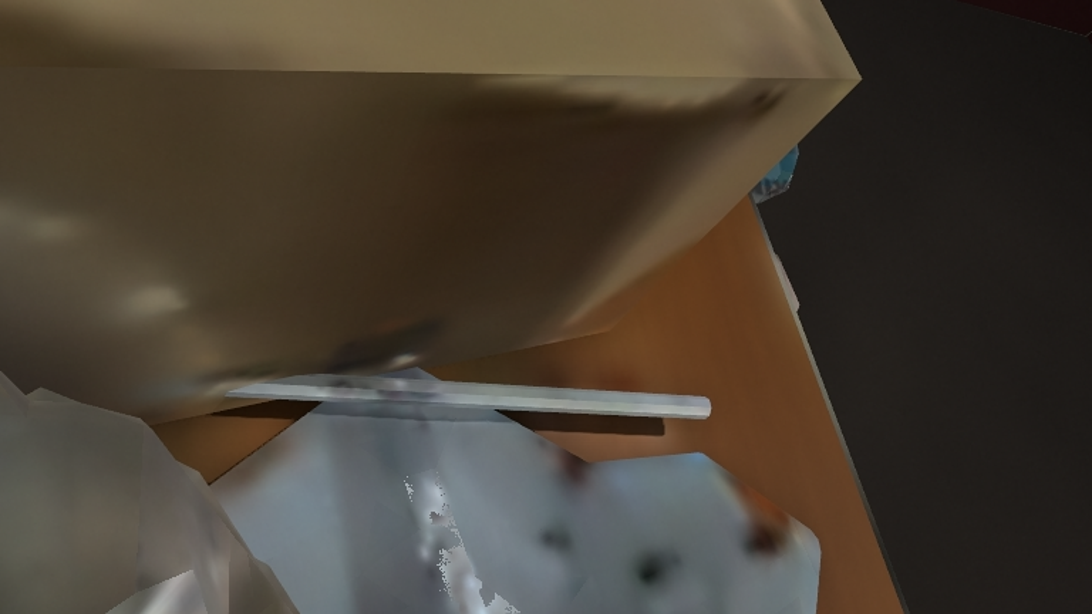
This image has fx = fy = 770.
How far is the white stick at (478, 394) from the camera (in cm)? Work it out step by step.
True span: about 13.2 cm
Opposite edges: (253, 384), (710, 406)
Span in pixels = sqrt((710 - 253)^2 + (406 - 384)^2) = 458 px
Depth = focal length * true span / span in pixels = 770 * 13.2 / 458 = 22.2 cm
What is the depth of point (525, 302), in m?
0.208
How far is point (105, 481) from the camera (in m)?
0.079
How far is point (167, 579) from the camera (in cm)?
7.5
